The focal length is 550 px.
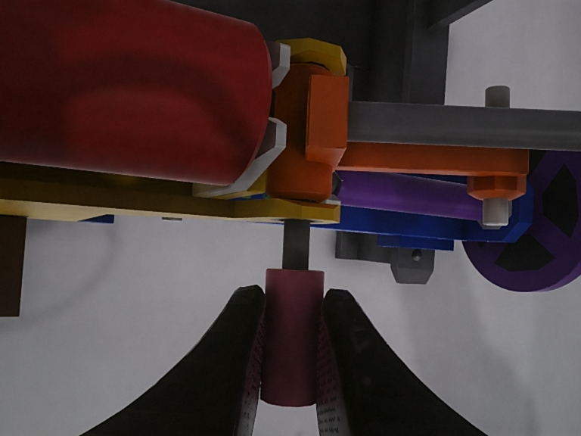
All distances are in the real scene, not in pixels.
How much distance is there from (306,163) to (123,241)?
0.14 metres

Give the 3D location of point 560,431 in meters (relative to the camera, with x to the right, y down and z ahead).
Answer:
(0.182, 0.144, 0.372)

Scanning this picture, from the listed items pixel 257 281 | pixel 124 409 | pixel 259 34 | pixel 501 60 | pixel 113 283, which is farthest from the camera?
pixel 501 60

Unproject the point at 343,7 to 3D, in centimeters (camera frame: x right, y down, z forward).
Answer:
(2.6, -10.5, 27.6)

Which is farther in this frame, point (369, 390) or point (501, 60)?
point (501, 60)

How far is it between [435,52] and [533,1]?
0.499ft

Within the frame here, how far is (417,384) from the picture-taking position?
0.08 m

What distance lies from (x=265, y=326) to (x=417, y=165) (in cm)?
5.1

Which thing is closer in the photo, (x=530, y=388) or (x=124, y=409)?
(x=124, y=409)

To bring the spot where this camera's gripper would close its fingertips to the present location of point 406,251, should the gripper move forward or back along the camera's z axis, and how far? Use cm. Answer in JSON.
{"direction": "forward", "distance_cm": 12.2}

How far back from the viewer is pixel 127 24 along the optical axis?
79mm

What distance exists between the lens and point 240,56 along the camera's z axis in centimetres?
8.8

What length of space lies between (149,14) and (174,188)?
0.151 ft

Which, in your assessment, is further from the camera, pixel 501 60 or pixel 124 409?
pixel 501 60

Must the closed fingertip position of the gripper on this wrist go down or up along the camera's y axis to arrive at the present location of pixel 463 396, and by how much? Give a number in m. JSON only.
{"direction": "down", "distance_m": 0.082}

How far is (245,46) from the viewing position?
89 millimetres

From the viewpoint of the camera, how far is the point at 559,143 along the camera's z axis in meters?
0.11

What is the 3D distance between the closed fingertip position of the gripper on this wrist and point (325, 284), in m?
0.16

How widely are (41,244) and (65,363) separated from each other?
0.05 meters

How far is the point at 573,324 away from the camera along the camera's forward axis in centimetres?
37.8

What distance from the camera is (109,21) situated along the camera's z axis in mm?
78

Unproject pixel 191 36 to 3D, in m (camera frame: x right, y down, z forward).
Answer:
(-0.015, -0.028, 0.084)

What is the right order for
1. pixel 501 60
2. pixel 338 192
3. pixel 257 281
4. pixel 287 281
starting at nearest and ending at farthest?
pixel 287 281, pixel 338 192, pixel 257 281, pixel 501 60

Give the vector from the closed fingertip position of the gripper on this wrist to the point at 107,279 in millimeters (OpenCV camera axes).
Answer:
(-76, 2, 104)

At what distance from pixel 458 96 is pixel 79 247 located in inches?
8.92

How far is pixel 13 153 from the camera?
8.0cm

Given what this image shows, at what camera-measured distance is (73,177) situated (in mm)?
111
